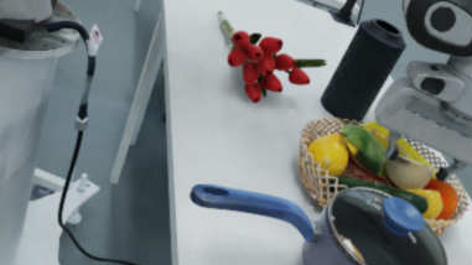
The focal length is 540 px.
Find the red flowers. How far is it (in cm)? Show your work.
Position in the image: (262, 61)
Endpoints: (246, 92), (272, 37)
Span in pixels = sqrt((272 - 246)^2 + (92 - 37)^2) = 61 px
Real span ≈ 11.1 cm
Depth = focal length * real span / span in pixels = 540 * 11.1 / 61 = 98.3 cm
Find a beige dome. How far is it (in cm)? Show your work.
Position in the image: (404, 167)
Endpoints: (386, 166), (428, 182)
Span in pixels = sqrt((428 - 386)^2 + (182 - 166)^2) = 45 px
Real span ≈ 7.1 cm
Depth = focal length * real span / span in pixels = 540 * 7.1 / 45 = 85.2 cm
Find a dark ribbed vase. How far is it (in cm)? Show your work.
Position in the image: (374, 56)
Endpoints: (342, 59), (385, 82)
Span in pixels = sqrt((385 - 342)^2 + (82 - 59)^2) = 49 px
Real span ≈ 9.6 cm
Depth = focal length * real span / span in pixels = 540 * 9.6 / 49 = 105.8 cm
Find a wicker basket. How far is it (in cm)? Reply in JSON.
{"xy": [310, 176], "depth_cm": 81.9}
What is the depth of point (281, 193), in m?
0.820
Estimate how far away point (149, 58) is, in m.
1.513
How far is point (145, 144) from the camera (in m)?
1.997
